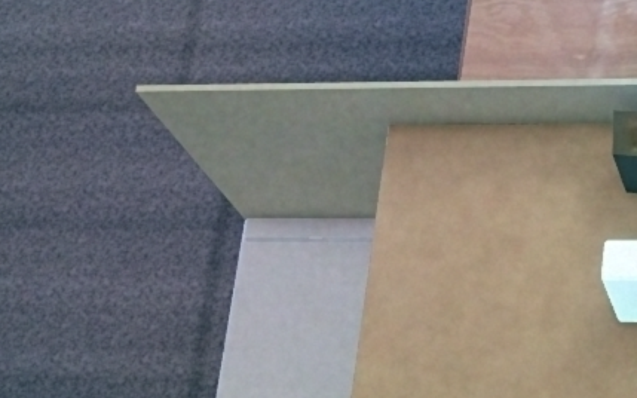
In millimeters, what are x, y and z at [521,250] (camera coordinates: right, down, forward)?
(146, 37, 1899)

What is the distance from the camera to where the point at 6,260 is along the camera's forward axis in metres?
3.04

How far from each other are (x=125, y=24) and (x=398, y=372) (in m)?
1.34

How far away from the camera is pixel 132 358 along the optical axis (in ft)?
9.64

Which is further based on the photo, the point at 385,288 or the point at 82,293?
the point at 82,293

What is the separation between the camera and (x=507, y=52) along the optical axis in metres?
2.09

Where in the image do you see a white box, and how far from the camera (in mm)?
(622, 262), 1793 mm

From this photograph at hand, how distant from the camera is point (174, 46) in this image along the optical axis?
3117mm

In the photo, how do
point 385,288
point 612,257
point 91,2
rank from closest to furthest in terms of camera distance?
point 612,257, point 385,288, point 91,2

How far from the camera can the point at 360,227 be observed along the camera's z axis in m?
2.17

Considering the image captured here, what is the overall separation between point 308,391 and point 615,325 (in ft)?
1.17

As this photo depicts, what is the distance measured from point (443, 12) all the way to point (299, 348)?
96.5cm

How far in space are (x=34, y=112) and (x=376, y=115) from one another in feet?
4.02

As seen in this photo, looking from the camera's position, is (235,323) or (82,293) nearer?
(235,323)

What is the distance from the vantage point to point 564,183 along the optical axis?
191.5 centimetres

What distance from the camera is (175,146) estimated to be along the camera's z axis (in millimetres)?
3052

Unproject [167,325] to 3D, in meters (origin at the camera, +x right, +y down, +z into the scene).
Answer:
(-0.169, 0.141, 2.945)

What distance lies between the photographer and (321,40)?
120.69 inches
